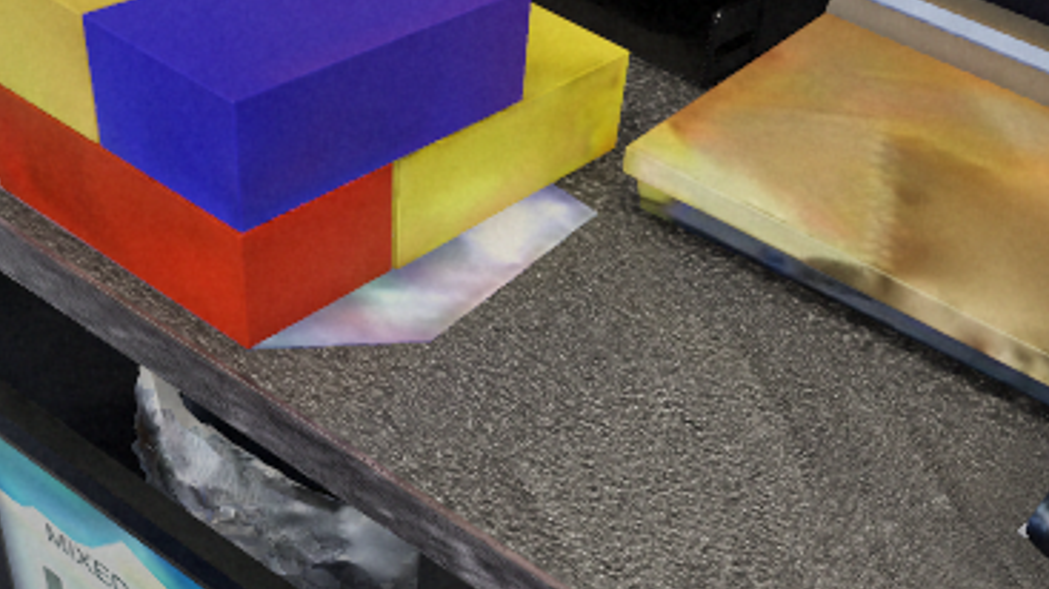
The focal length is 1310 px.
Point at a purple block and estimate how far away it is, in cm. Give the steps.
Position in the image: (330, 92)
Edges: (100, 141), (531, 12)
Size in the image = sqrt((531 - 100)^2 + (141 - 12)^2) = 450 px
Actual size ≈ 21.4 cm
Distance from the camera = focal length * actual size / size in the image = 1310 * 21.4 / 450 = 62.3 cm
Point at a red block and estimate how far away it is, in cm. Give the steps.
Position in the image: (347, 238)
Edges: (0, 184), (390, 271)
Size in the image = sqrt((390 - 0)^2 + (271 - 184)^2) = 400 px
Actual size ≈ 20.2 cm
Distance from the camera = focal length * actual size / size in the image = 1310 * 20.2 / 400 = 66.2 cm
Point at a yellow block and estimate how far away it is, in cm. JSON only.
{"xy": [424, 184], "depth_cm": 66.9}
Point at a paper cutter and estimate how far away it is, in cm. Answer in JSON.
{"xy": [1038, 152], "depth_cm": 80.8}
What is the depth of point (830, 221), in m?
0.702
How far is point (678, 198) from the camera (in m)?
0.719
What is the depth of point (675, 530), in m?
0.587
